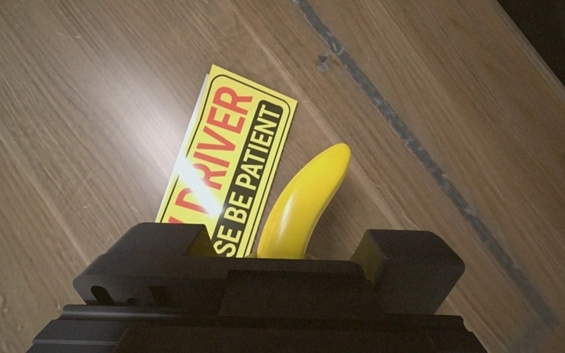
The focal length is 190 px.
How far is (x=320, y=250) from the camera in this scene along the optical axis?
8.54 inches

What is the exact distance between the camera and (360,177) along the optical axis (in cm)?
23.2

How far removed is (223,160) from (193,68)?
114 mm

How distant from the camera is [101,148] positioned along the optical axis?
0.664 feet

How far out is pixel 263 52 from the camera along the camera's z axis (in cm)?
23.6

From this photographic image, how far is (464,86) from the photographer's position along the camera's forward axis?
0.264 meters

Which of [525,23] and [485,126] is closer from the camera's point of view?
[485,126]

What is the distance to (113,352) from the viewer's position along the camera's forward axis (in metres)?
0.028

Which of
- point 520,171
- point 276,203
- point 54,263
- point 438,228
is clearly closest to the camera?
point 276,203

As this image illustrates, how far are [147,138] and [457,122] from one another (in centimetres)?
38.0

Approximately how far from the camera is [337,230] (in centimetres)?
22.2

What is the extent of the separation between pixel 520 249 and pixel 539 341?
0.353ft

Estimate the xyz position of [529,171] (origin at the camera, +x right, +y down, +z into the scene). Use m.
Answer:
(0.332, -0.007, 0.261)

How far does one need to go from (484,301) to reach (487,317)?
0.018 metres

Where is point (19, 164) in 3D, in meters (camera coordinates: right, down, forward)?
(-0.261, -0.012, 0.192)

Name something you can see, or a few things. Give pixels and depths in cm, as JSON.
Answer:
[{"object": "bumper sticker", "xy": [239, 142], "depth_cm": 21.6}, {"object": "yellow banana", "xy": [292, 208], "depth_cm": 13.1}]

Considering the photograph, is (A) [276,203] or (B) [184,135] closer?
(A) [276,203]

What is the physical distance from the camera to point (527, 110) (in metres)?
0.273
